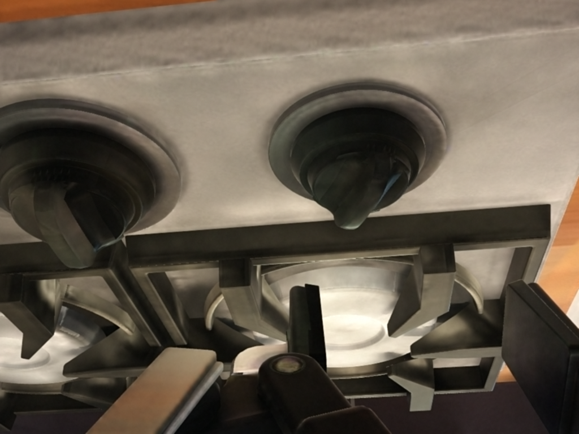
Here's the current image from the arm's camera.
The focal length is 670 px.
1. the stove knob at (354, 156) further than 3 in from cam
yes
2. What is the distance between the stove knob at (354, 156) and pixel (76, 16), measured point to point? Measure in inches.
About 3.1 in, straight-line.
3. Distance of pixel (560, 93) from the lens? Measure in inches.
Its depth is about 6.7 in.
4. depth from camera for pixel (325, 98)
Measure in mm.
About 167 mm from the camera.
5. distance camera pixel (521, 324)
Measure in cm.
It's 15.6 cm away.
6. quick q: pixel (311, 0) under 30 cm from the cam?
yes
